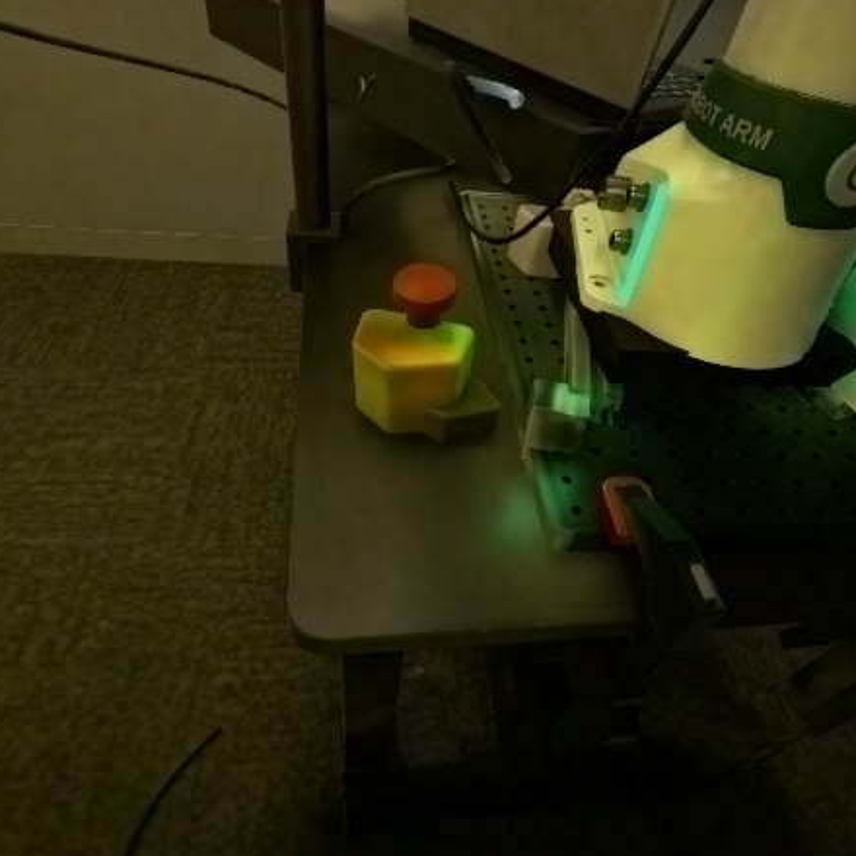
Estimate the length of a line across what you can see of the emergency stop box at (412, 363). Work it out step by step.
Physical span ≈ 8.0 cm
Edge pixels: (356, 383), (474, 342)
Span in the image = √((474 - 356)² + (383 - 342)²) = 125 px
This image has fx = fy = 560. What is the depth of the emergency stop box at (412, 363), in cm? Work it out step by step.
Distance from the camera = focal length · physical span / span in the image = 560 · 8.0 / 125 = 35.8 cm
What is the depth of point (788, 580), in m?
0.33
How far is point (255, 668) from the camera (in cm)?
108.4
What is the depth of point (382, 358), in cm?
33.6
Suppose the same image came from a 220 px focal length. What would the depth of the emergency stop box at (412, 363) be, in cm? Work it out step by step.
Distance from the camera = focal length · physical span / span in the image = 220 · 8.0 / 125 = 14.1 cm
